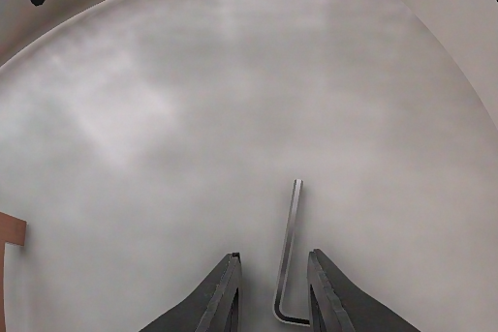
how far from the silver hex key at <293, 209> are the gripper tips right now 0.024 metres in a straight line.
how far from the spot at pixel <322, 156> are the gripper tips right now 0.056 metres in a straight line.
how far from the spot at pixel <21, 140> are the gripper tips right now 0.234 metres in a straight line.
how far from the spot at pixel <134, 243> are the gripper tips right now 0.069 metres in a straight line.
